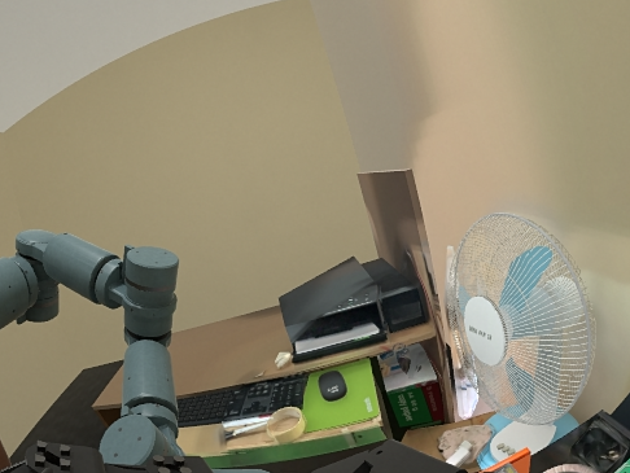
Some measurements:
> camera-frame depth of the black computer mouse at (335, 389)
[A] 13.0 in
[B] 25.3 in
[B] 25.3 in
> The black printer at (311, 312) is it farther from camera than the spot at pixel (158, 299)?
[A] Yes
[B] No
[A] Yes
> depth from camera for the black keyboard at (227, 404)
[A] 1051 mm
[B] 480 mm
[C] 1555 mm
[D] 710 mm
[D] 710 mm
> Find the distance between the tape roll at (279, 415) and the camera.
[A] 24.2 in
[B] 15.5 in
[A] 24.2 in
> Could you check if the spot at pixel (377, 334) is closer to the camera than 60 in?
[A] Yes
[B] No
[A] Yes
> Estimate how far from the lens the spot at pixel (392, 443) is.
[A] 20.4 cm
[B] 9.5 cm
[B] 9.5 cm
